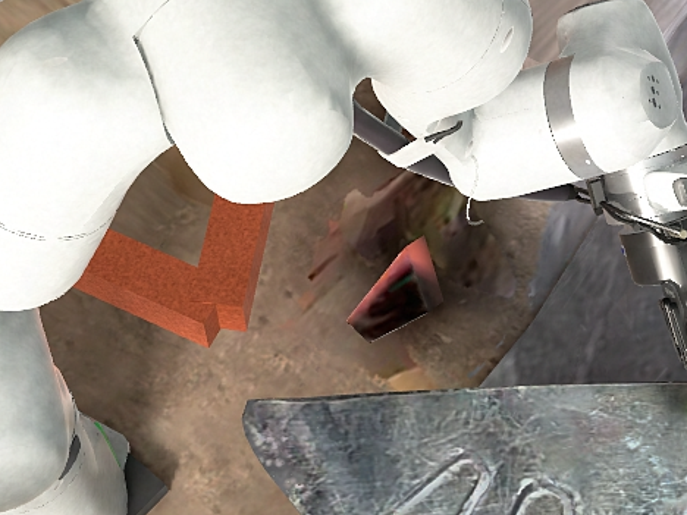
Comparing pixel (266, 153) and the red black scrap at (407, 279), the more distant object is the red black scrap at (407, 279).
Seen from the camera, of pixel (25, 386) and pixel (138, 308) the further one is pixel (138, 308).
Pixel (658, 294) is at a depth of 158 cm.
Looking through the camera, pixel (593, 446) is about 139 cm away.
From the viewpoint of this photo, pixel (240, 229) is 146 cm away.
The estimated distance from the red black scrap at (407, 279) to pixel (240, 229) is 19 cm.
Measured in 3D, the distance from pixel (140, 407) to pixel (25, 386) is 42 cm.
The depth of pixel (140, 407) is 154 cm.
